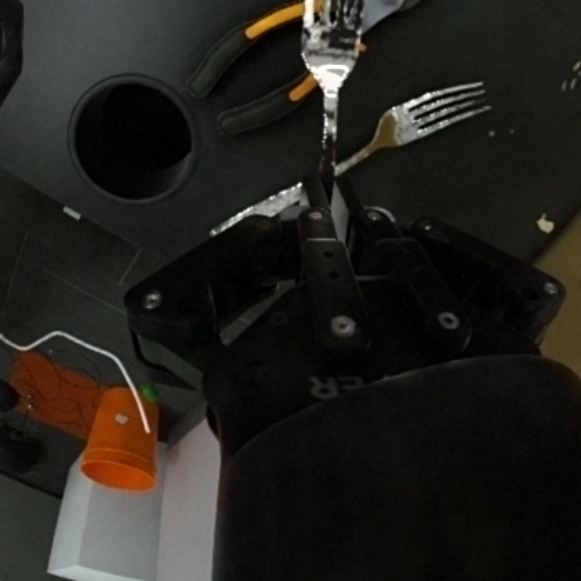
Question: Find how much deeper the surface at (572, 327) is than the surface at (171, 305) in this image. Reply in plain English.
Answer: The surface at (572, 327) is more remote from the camera than the surface at (171, 305) by 157 mm.

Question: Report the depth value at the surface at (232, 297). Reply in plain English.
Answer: The estimated depth of the surface at (232, 297) from the camera is 116 mm.

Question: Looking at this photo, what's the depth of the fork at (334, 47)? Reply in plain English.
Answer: The depth of the fork at (334, 47) is 134 mm.

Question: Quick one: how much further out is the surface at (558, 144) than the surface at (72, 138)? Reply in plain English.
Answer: Relative to the camera, the surface at (558, 144) is deeper than the surface at (72, 138) by 40 mm.

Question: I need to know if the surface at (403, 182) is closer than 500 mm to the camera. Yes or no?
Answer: yes

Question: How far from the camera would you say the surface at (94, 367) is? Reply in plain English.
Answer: The surface at (94, 367) is at a depth of 1422 mm.

